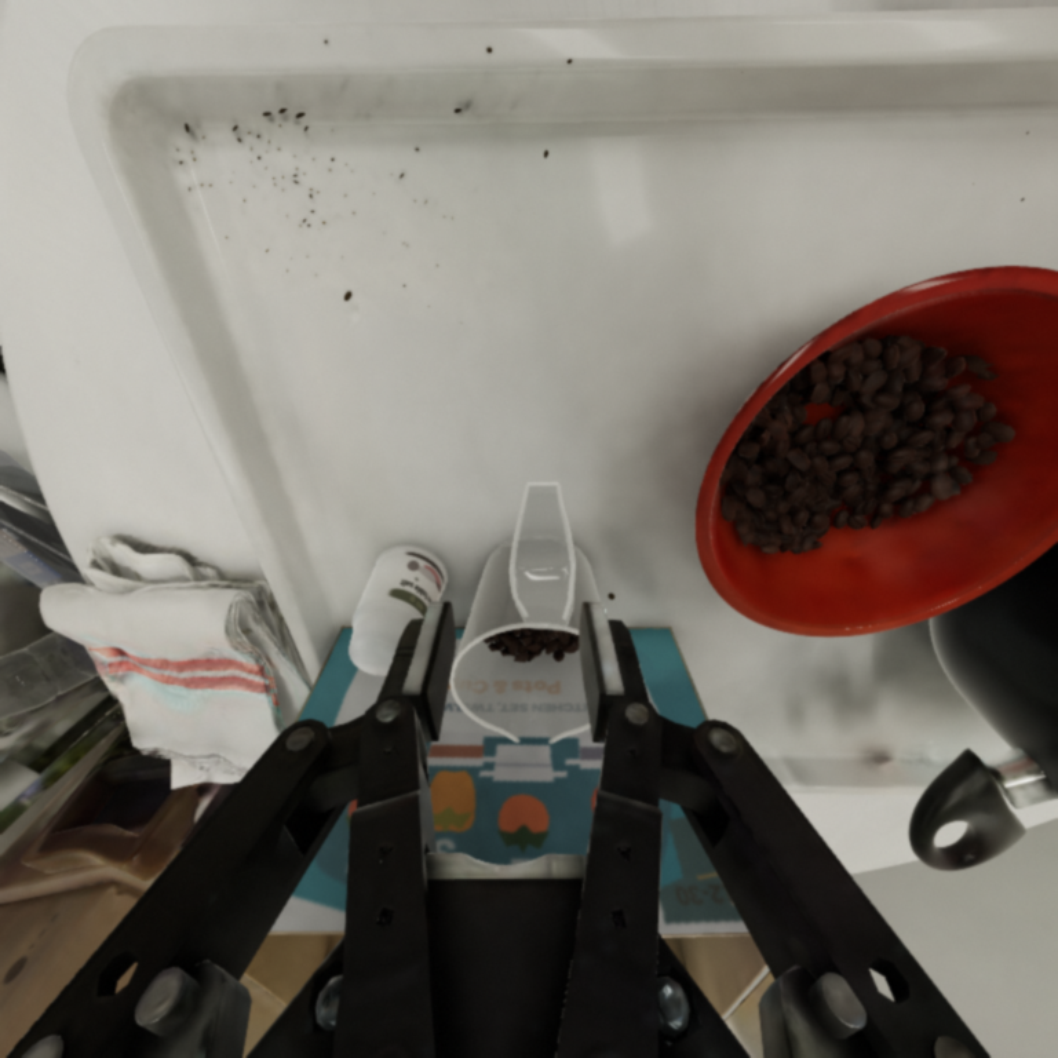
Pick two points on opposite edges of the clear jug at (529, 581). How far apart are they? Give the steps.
Actual span ≈ 13.9 cm
Edges: (517, 742), (537, 482)
Apparent span = √((537 - 517)² + (742 - 482)²) = 261 px
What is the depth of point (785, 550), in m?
0.238
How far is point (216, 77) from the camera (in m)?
0.138
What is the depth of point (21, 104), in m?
0.164
